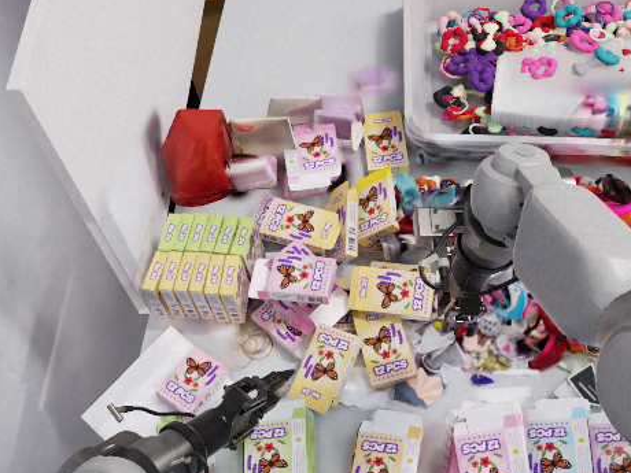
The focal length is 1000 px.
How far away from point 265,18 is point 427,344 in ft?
2.400

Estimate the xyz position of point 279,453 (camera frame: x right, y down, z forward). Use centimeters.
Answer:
(-4.9, 29.2, 133.1)

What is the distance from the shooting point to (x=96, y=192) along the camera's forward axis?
4.325ft

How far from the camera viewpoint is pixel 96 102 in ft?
4.345

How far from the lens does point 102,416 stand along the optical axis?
1447 millimetres

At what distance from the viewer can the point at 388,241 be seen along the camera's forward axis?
1.468 metres

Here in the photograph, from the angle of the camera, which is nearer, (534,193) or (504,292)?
(534,193)

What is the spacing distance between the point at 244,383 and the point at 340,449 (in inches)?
9.54

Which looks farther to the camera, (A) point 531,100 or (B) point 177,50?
(B) point 177,50

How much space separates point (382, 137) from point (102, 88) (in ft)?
1.600

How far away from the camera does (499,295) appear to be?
4.630 ft

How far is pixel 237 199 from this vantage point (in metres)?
1.629

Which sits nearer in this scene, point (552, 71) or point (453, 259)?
point (453, 259)

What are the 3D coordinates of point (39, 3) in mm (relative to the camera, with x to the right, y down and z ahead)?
(-318, -268, 1169)

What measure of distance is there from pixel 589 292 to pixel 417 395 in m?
0.575

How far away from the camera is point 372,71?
5.701ft

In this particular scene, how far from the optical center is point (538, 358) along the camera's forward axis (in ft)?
4.607
